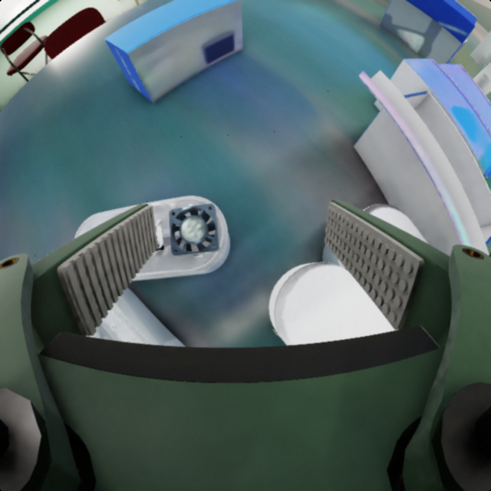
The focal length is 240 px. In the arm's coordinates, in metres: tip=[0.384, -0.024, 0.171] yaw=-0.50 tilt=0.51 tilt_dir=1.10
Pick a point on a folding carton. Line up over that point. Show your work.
Folding carton: at (166, 41)
Where the gripper would land: (244, 248)
Error right in the image ≈ -0.089 m
Error up in the image ≈ 0.246 m
Image right, in the arm's axes = (cos(yaw), sin(yaw)) = (cos(-0.50), sin(-0.50)) = (0.878, -0.479)
Image up, in the arm's axes = (-sin(yaw), cos(yaw)) = (0.479, 0.878)
Move = error right · image right + error up · image up = -0.089 · (0.878, -0.479) + 0.246 · (0.479, 0.878) = (0.040, 0.259) m
Target = tip + move = (0.384, -0.024) + (0.040, 0.259) = (0.424, 0.235) m
Distance to move = √(0.040² + 0.259²) = 0.262 m
Lined up already (within 0.02 m)? 0.262 ≥ 0.02, so no
